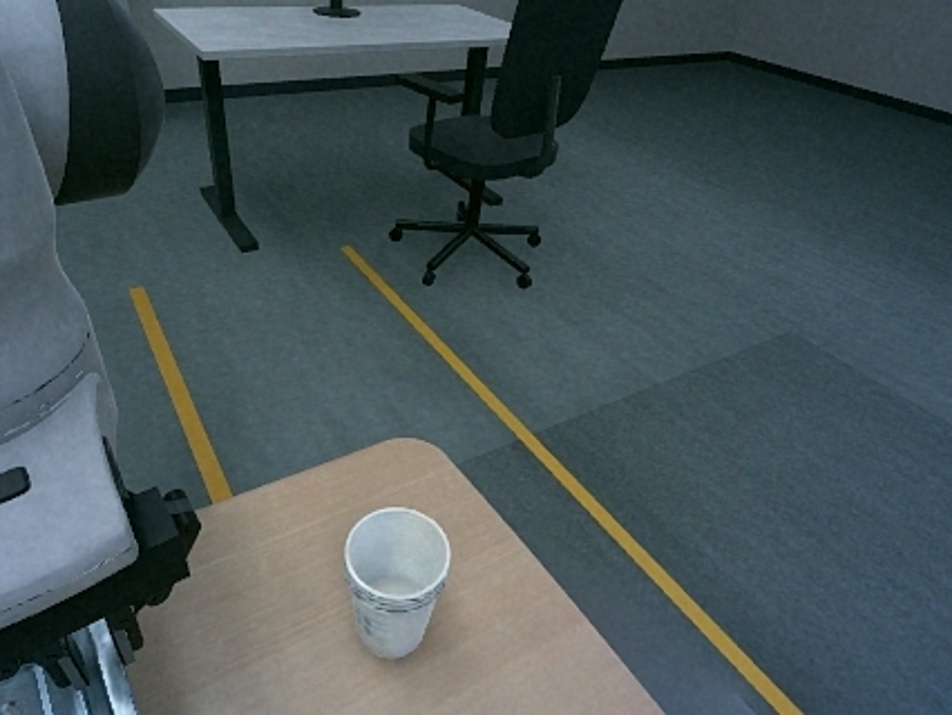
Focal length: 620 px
Input: How much jaw opening does the white paper cups at [385, 564] require? Report lengths in cm. Round it.
Output: approximately 8 cm
Input: What's the spatial distance between the paper cup at [392, 642] and the white paper cups at [385, 564]? Report lengths in cm. Round it.
Output: approximately 6 cm
Input: distance from camera to the white paper cups at [385, 564]? Report lengths in cm. Round it.
Output: approximately 49 cm
